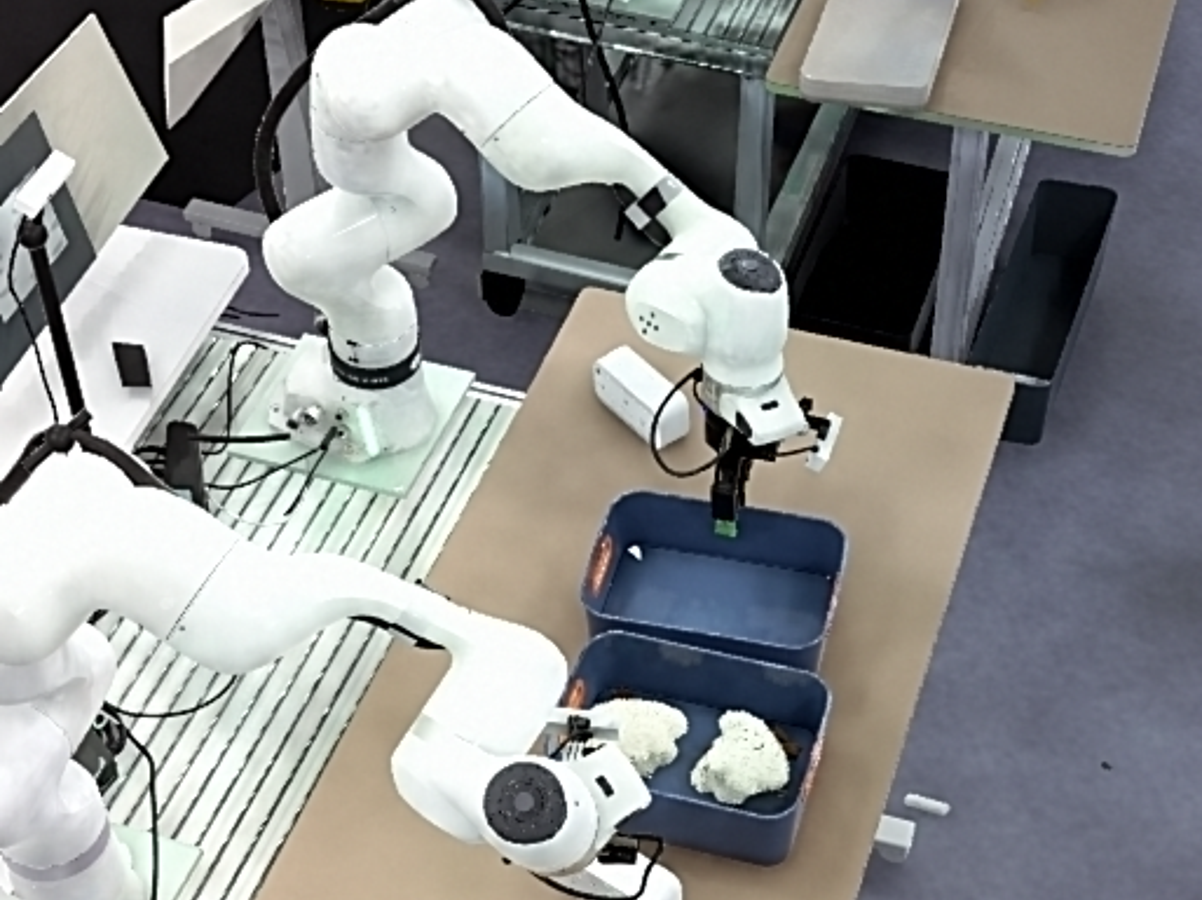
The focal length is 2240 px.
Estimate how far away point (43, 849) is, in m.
2.237
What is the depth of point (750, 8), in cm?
373.7
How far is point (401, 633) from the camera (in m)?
1.946
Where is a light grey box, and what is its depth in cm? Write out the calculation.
Pixel: (910, 22)
Opposite edges: (820, 18), (941, 56)
Span in the image = sqrt((941 - 820)^2 + (56 - 18)^2) = 127 px
Actual span ≈ 21.4 cm
Distance = focal length * actual span / span in the image = 2240 * 21.4 / 127 = 377.4 cm
